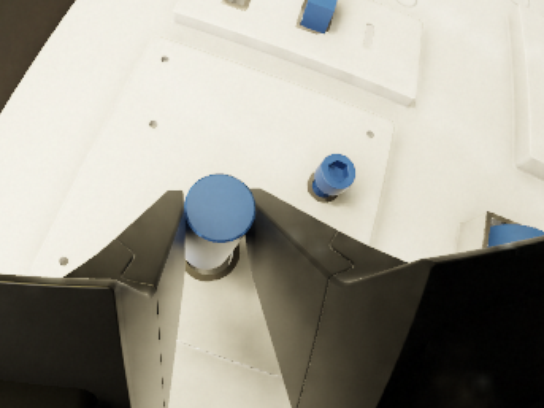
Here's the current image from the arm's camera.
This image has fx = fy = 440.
Estimate the distance between the camera and the blue peg at <210, 240>.
approximately 0.094 m
Estimate the distance between the camera and the point at <34, 248>.
approximately 0.145 m
Estimate the distance between the camera and the point at <449, 40>.
approximately 0.212 m
